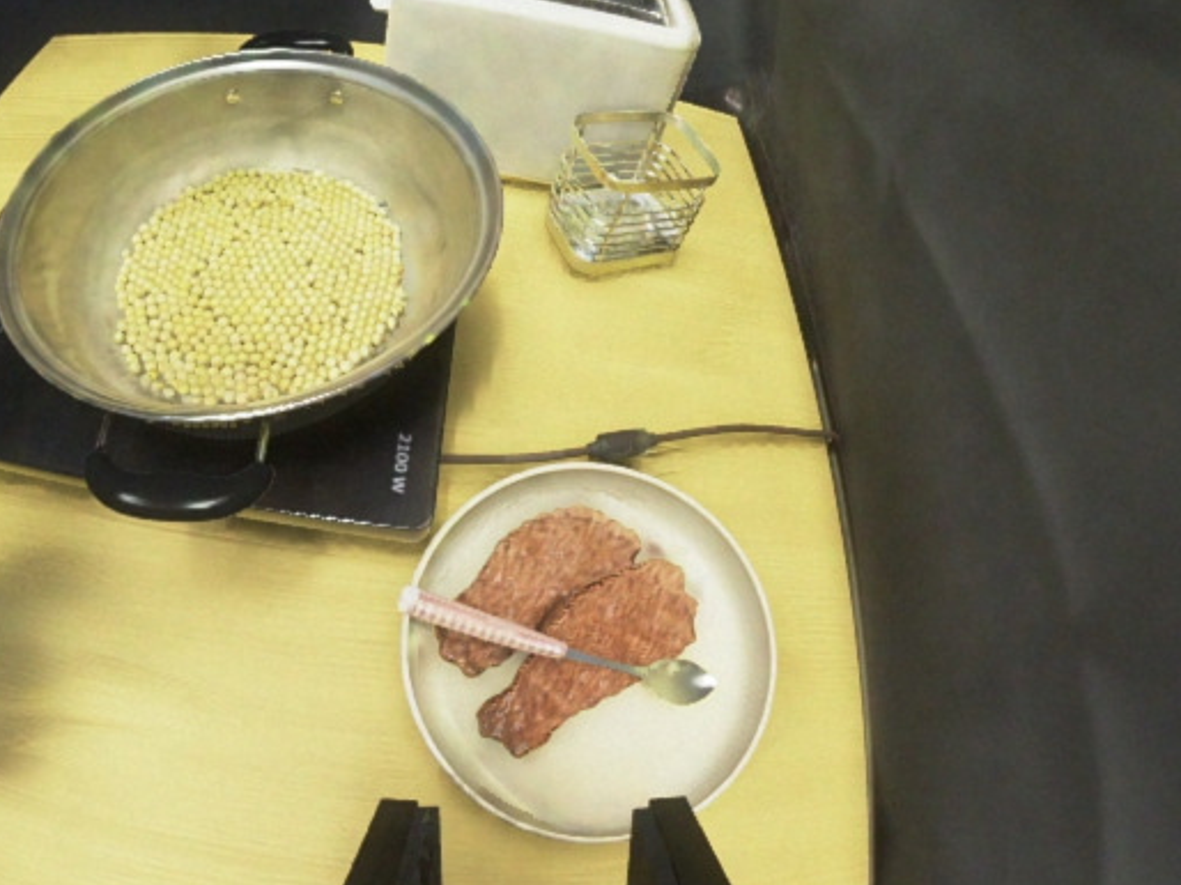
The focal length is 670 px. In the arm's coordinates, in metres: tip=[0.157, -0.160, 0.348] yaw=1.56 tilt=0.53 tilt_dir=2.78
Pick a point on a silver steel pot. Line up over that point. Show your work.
Silver steel pot: at (134, 164)
Where the gripper would land: (430, 793)
Gap right in the picture ~ -0.227 m
Gap up in the picture ~ 0.346 m
Picture right, in the arm's axes = (cos(yaw), sin(yaw)) = (cos(1.56), sin(1.56)) = (0.011, 1.000)
Picture up, in the arm's axes = (-sin(yaw), cos(yaw)) = (-1.000, 0.011)
Move = gap right * picture right + gap up * picture up = -0.227 * (0.011, 1.000) + 0.346 * (-1.000, 0.011) = (-0.348, -0.223) m
Goal = tip + move = (0.157, -0.160) + (-0.348, -0.223) = (-0.191, -0.383) m
Length of the move = sqrt((-0.348)**2 + (-0.223)**2) = 0.413 m
Lined up to begin with (within 0.02 m)? 0.413 >= 0.02, so no
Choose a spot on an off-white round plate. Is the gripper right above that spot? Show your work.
Off-white round plate: at (614, 745)
Where the gripper would land: (430, 793)
Gap right in the picture ~ 0.101 m
Gap up in the picture ~ 0.027 m
Picture right, in the arm's axes = (cos(yaw), sin(yaw)) = (cos(1.56), sin(1.56)) = (0.011, 1.000)
Picture up, in the arm's axes = (-sin(yaw), cos(yaw)) = (-1.000, 0.011)
Move = gap right * picture right + gap up * picture up = 0.101 * (0.011, 1.000) + 0.027 * (-1.000, 0.011) = (-0.026, 0.101) m
Goal = tip + move = (0.157, -0.160) + (-0.026, 0.101) = (0.131, -0.059) m
Length of the move = sqrt((-0.026)**2 + 0.101**2) = 0.104 m
Lined up (within 0.02 m)? 0.104 >= 0.02, so no
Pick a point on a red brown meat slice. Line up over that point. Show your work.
Red brown meat slice: at (552, 559)
Where the gripper would land: (430, 793)
Gap right in the picture ~ 0.065 m
Gap up in the picture ~ 0.133 m
Picture right, in the arm's axes = (cos(yaw), sin(yaw)) = (cos(1.56), sin(1.56)) = (0.011, 1.000)
Picture up, in the arm's axes = (-sin(yaw), cos(yaw)) = (-1.000, 0.011)
Move = gap right * picture right + gap up * picture up = 0.065 * (0.011, 1.000) + 0.133 * (-1.000, 0.011) = (-0.132, 0.066) m
Goal = tip + move = (0.157, -0.160) + (-0.132, 0.066) = (0.025, -0.094) m
Length of the move = sqrt((-0.132)**2 + 0.066**2) = 0.148 m
Lined up to begin with (within 0.02 m)? 0.148 >= 0.02, so no
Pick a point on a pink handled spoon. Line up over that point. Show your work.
Pink handled spoon: at (672, 683)
Where the gripper would land: (430, 793)
Gap right in the picture ~ 0.135 m
Gap up in the picture ~ 0.061 m
Picture right, in the arm's axes = (cos(yaw), sin(yaw)) = (cos(1.56), sin(1.56)) = (0.011, 1.000)
Picture up, in the arm's axes = (-sin(yaw), cos(yaw)) = (-1.000, 0.011)
Move = gap right * picture right + gap up * picture up = 0.135 * (0.011, 1.000) + 0.061 * (-1.000, 0.011) = (-0.060, 0.136) m
Goal = tip + move = (0.157, -0.160) + (-0.060, 0.136) = (0.097, -0.024) m
Length of the move = sqrt((-0.060)**2 + 0.136**2) = 0.149 m
Lined up to begin with (within 0.02 m)? 0.149 >= 0.02, so no
